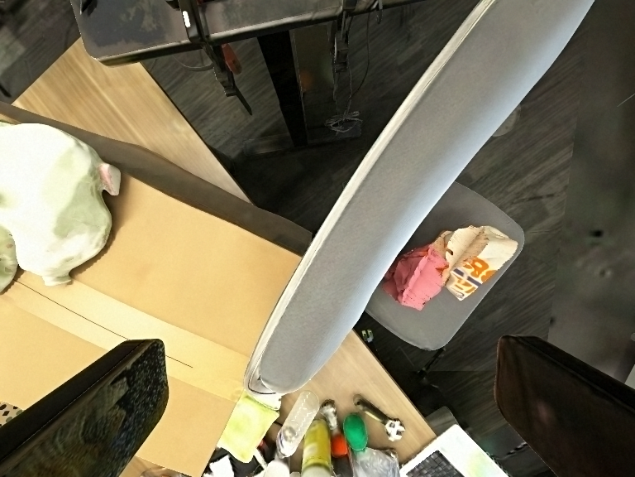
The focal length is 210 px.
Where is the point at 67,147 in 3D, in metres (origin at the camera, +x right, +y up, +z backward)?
(-0.236, 0.085, -0.194)

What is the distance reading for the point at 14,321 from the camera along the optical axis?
25.8cm

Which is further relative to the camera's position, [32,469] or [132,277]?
[132,277]

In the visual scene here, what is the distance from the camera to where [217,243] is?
0.802 feet

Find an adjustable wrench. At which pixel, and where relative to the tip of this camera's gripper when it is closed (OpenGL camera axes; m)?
(393,436), offset (0.204, -0.504, -0.492)

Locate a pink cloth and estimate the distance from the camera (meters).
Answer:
[403,282], 0.534 meters

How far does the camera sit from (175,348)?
259 mm

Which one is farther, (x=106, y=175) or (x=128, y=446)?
(x=106, y=175)

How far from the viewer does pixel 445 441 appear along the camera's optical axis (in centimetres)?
56.0

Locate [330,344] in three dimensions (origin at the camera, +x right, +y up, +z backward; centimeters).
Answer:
(1.3, -10.7, -20.9)

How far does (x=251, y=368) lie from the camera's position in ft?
0.579

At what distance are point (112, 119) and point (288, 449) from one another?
88.9 cm

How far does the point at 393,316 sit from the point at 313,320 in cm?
59.8

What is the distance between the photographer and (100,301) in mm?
252

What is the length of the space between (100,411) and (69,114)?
2.482 ft

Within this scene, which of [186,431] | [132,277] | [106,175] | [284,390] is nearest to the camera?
[284,390]

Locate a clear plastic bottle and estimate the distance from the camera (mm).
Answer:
(292, 433), 506 mm

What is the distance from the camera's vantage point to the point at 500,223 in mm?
622

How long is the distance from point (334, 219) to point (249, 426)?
0.588 meters

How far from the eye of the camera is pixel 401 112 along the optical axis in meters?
0.150

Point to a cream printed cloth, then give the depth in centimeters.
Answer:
[482, 244], 52.4 centimeters
